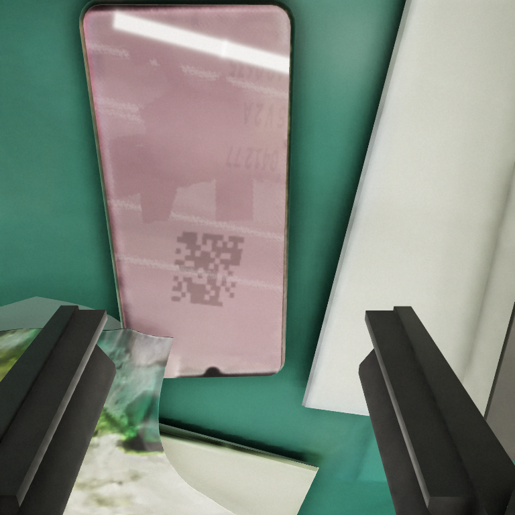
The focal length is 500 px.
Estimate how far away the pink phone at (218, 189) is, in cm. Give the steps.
True size ≈ 6.7 cm
Endpoints: (101, 189), (290, 189)
Size in pixels = 290 - 101 = 189 px
Distance = focal length × true size / size in pixels = 500 × 6.7 / 189 = 17.7 cm
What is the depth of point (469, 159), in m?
0.17
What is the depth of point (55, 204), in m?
0.19
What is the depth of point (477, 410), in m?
0.10
